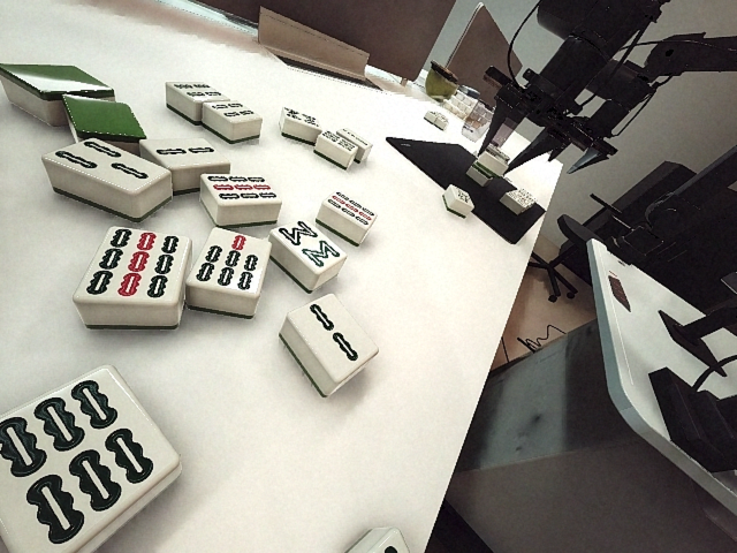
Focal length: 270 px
Which is at a greater distance from the camera, the spot at (x=98, y=413) or the spot at (x=704, y=375)?
Answer: the spot at (x=704, y=375)
Can you tell how far the spot at (x=270, y=365) is from the camera, in centimetres?
Answer: 13.7 centimetres
Depth of the spot at (x=682, y=437) from the viewer, in centimetres?
Answer: 24.0 centimetres
How far is the spot at (x=270, y=365) from the spot at (x=74, y=32), in centimetres?
Answer: 39.3 centimetres
Find the depth of the spot at (x=236, y=27). Report lengths in centimetres.
Answer: 54.7 centimetres
